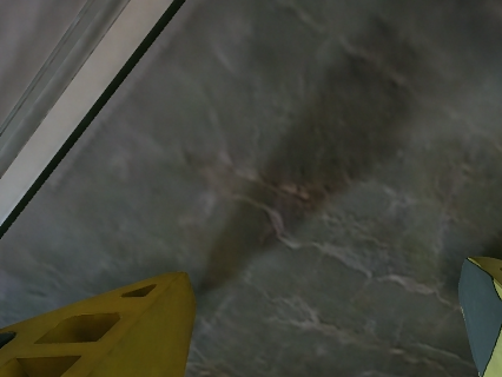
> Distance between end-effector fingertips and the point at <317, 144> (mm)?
35mm
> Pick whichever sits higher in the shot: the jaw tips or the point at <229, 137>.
The point at <229, 137>
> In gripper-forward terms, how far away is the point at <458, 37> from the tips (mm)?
12mm
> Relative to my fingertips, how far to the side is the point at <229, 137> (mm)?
Left by 22mm
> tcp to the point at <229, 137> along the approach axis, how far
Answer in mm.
8mm
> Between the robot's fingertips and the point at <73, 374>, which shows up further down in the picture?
The point at <73, 374>
